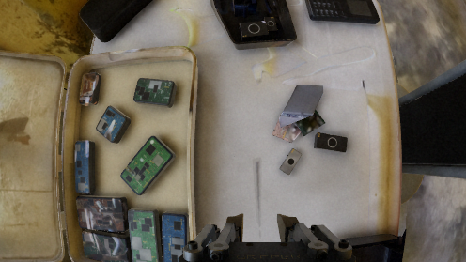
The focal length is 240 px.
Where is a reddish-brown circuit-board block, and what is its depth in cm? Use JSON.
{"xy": [97, 209], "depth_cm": 27.0}
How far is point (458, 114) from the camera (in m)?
0.307
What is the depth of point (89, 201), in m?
0.270
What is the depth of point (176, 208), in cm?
29.0
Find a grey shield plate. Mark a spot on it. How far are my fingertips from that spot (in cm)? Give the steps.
Where the fingertips would meet: at (260, 215), depth ~ 22.7 cm
Grey shield plate: at (297, 106), depth ~ 29.9 cm
Forward = object depth - fingertip depth = 29.9 - 22.7 = 7.2 cm
Right of the fingertips ~ 5.0 cm
Down from the fingertips ~ -11.9 cm
Distance = sqrt(forward**2 + right**2 + down**2) = sqrt(7.2**2 + 5.0**2 + (-11.9)**2) = 14.8 cm
